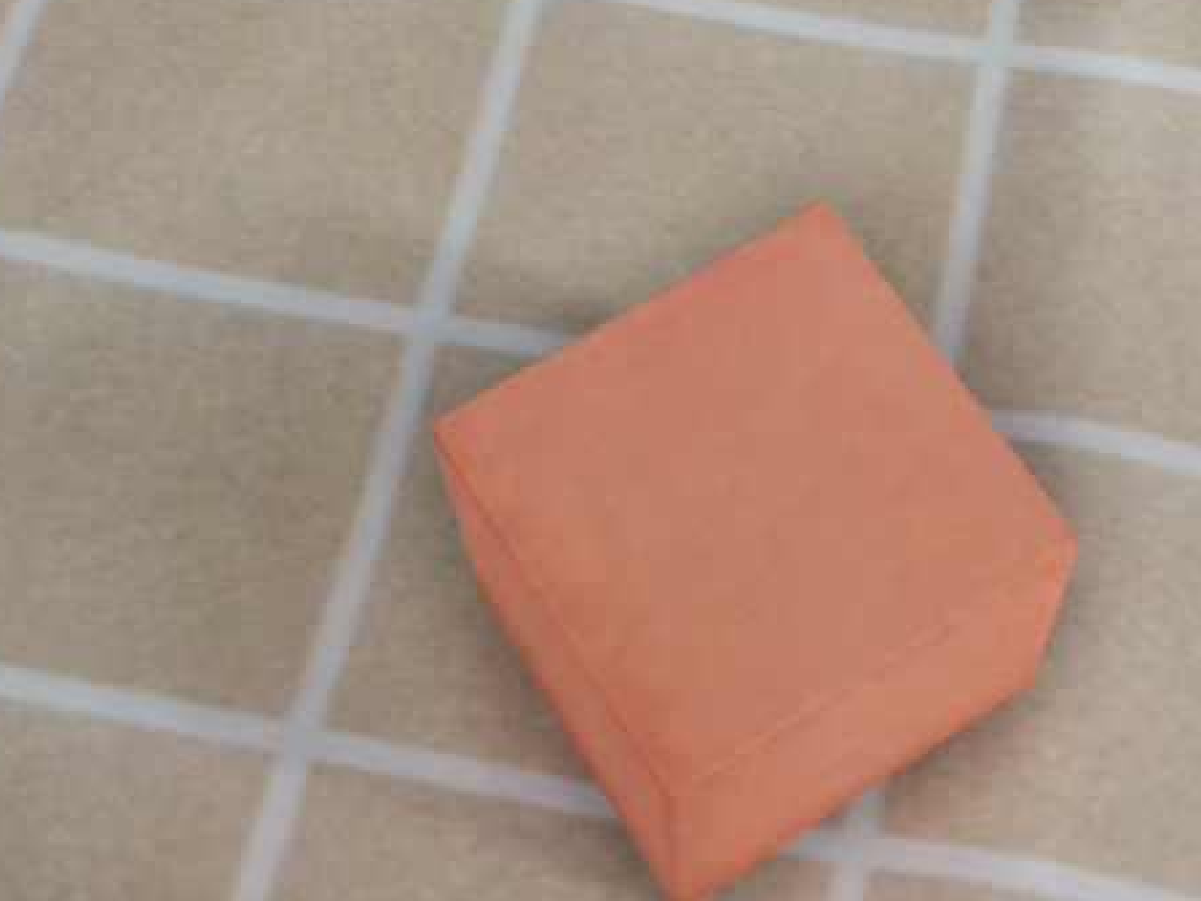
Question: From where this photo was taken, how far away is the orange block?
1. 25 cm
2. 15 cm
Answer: 2

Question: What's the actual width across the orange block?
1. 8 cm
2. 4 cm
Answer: 2

